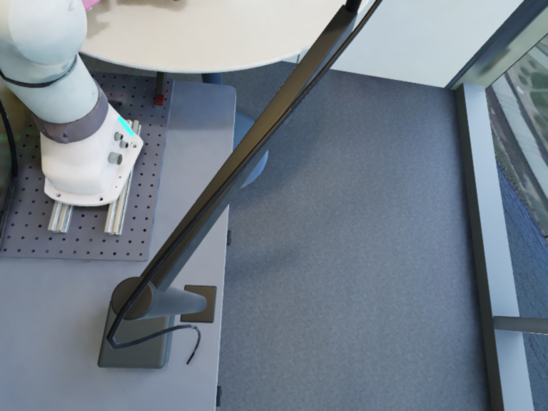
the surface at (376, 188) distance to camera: 1729 millimetres
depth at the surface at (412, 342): 1485 millimetres
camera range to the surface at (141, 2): 572 millimetres
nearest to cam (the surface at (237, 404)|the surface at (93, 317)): the surface at (93, 317)
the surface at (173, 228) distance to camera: 649 millimetres
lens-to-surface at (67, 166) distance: 545 millimetres
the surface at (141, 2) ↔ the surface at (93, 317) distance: 610 millimetres
